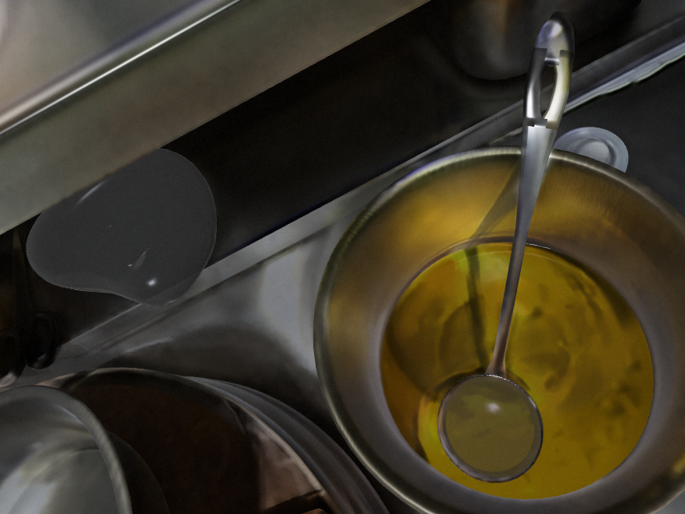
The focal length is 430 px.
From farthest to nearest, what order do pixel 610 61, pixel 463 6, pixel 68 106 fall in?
pixel 610 61
pixel 463 6
pixel 68 106

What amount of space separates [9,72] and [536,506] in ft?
0.865

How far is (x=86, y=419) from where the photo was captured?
20.6cm

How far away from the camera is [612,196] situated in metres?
0.225

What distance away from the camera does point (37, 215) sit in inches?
18.75

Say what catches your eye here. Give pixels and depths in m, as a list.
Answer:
- steel ladle (494, 414): 0.283 m
- dark utensil (26, 344): 0.398 m

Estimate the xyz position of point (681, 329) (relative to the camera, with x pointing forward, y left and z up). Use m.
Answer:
(0.212, -0.173, -0.037)

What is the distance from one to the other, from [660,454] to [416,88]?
32.4cm

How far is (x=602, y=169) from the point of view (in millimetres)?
221

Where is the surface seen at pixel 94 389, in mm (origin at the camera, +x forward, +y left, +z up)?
(306, 171, -92)

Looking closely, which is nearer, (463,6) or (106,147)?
(106,147)

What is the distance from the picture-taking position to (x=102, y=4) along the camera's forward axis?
12.7 centimetres

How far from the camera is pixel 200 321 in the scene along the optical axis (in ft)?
1.322

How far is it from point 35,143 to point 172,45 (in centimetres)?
4.8

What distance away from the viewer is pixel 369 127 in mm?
388

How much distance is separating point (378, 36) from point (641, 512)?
16.56 inches

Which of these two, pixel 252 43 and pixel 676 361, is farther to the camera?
pixel 676 361

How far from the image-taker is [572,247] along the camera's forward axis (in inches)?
11.47
